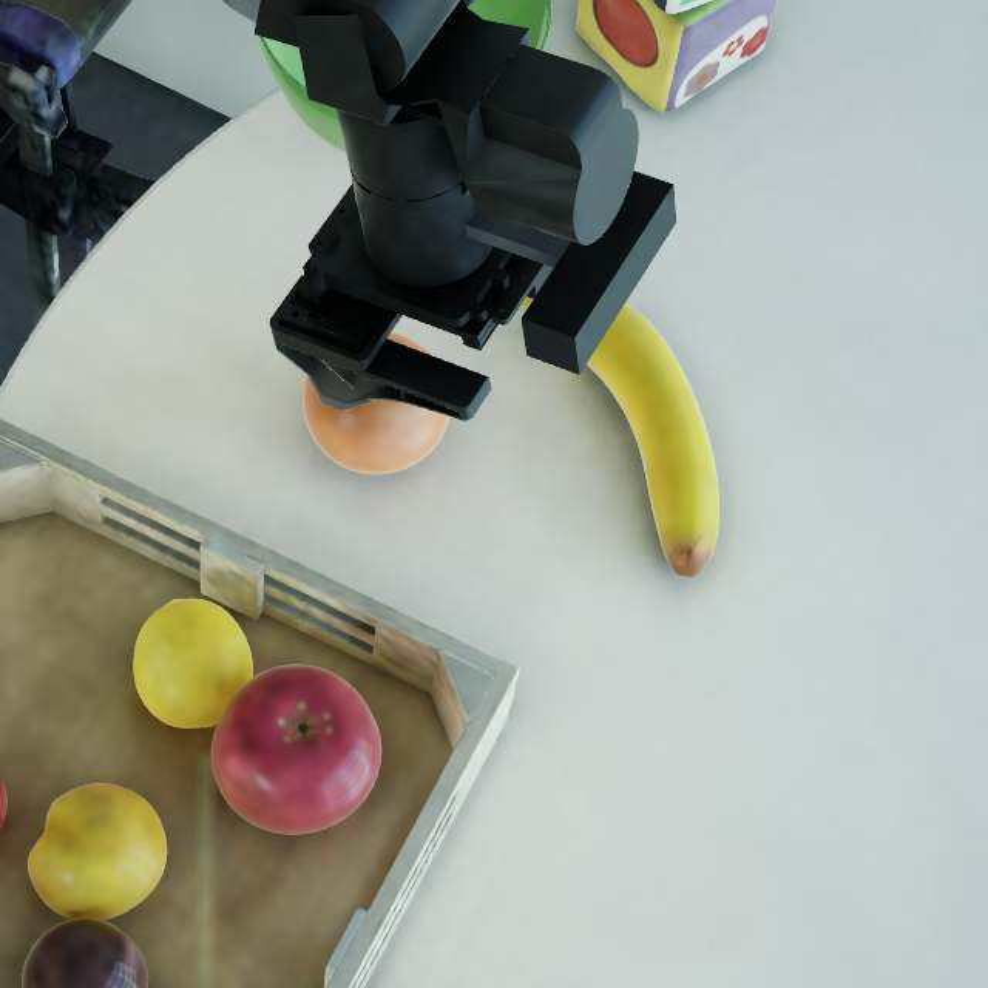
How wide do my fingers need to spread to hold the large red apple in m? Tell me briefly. Around 0.08 m across.
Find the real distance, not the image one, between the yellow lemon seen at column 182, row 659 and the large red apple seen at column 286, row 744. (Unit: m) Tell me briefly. roughly 0.07 m
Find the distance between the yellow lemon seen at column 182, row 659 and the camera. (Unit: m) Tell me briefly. Approximately 1.22 m.
